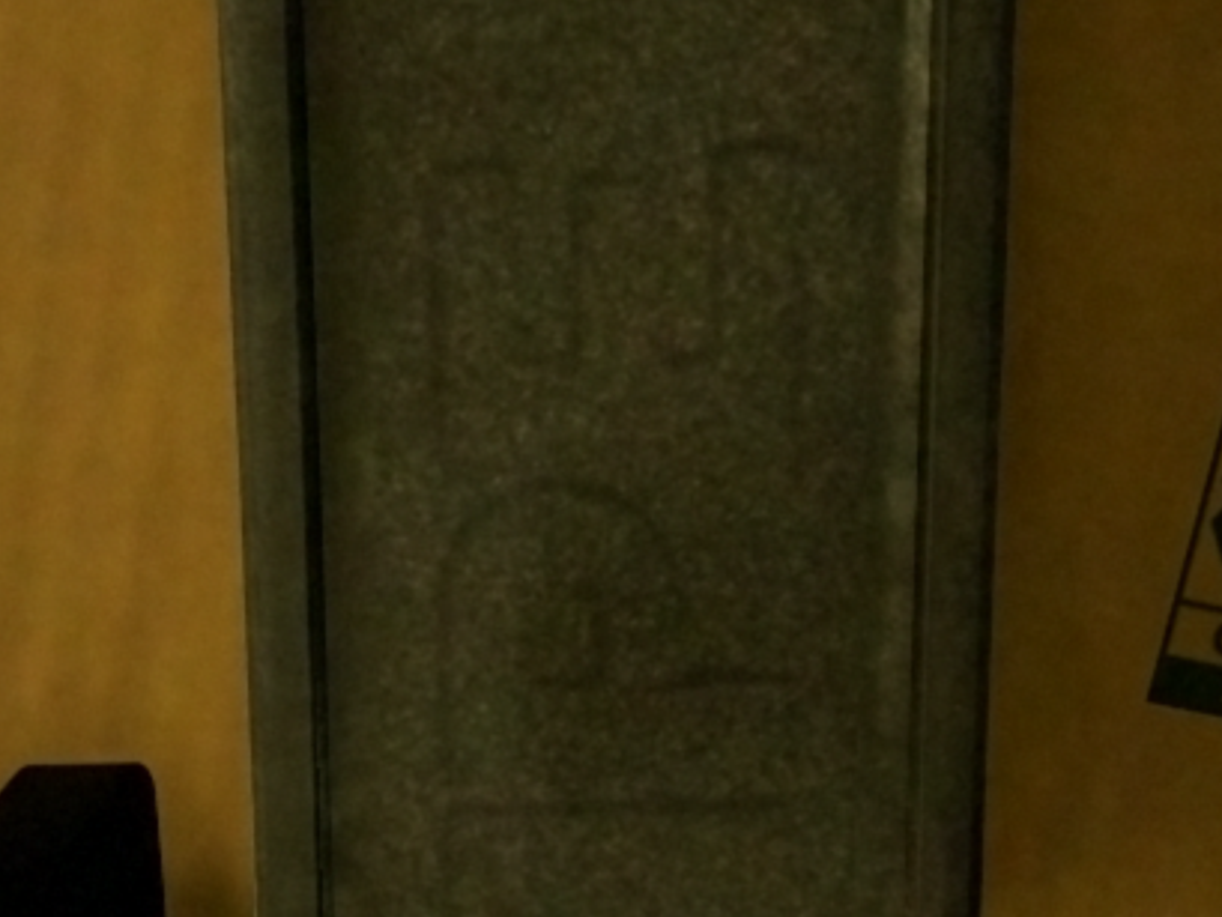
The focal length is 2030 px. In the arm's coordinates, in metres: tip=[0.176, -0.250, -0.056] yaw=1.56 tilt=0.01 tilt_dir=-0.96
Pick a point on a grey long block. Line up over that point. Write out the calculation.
Grey long block: at (751, 527)
Going straight down, the gripper lands at: (773, 717)
Offset right in the image ≈ -0.002 m
Offset up in the image ≈ 0.014 m
Image right, in the arm's axes = (cos(yaw), sin(yaw)) = (cos(1.56), sin(1.56)) = (0.011, 1.000)
Image up, in the arm's axes = (-sin(yaw), cos(yaw)) = (-1.000, 0.011)
Move = offset right × image right + offset up × image up = -0.002 × (0.011, 1.000) + 0.014 × (-1.000, 0.011) = (-0.014, -0.002) m
New position = tip + move = (0.176, -0.250) + (-0.014, -0.002) = (0.162, -0.252) m
Length of the move = √((-0.014)² + (-0.002)²) = 0.014 m
Lined up before the move (within 0.02 m)? 0.014 < 0.02, so yes
